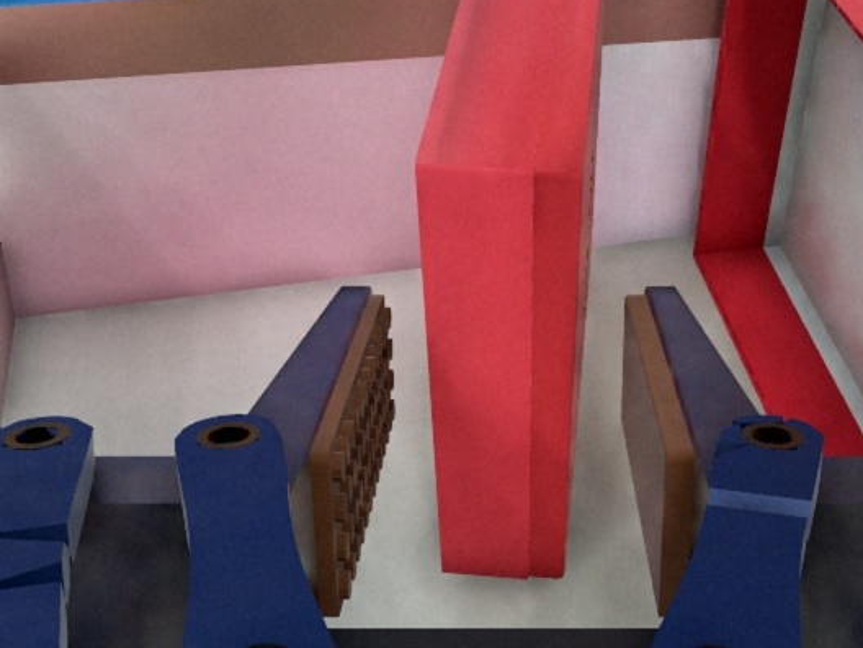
Q1. how much to nudge the hand left or right for point x=97, y=333
[A] left by 9 centimeters
[B] right by 9 centimeters
A1. [A] left by 9 centimeters

Q2. Compute the distance from the fingertips to point x=278, y=87.
[A] 5 centimeters
[B] 10 centimeters
[C] 1 centimeter
[D] 2 centimeters
A2. [B] 10 centimeters

Q3. lateral offset of point x=203, y=198 from the gripper fingers?
[A] right by 7 centimeters
[B] left by 7 centimeters
A3. [B] left by 7 centimeters

Q4. find the forward offset of point x=203, y=198 from the fingertips along the tool axis
[A] 9 centimeters
[B] 5 centimeters
[C] 2 centimeters
A4. [A] 9 centimeters

